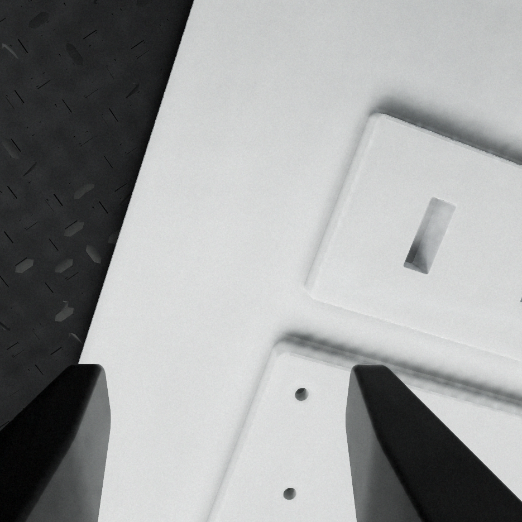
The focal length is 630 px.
Before grasping point (506, 435), what lateral and vertical alignment move is needed? (Unit: inches) Answer in a sentence. Answer: Shift 3.1 inches to the right and 3.2 inches down.
Is the gripper more to the left than point (431, 89) is? Write 1 for yes and 0 for no. Answer: 1
Please tell me the depth of point (506, 435) as seen from the camera. (Unit: inches) Tell me briefly. Answer: Roughly 7.1 inches.
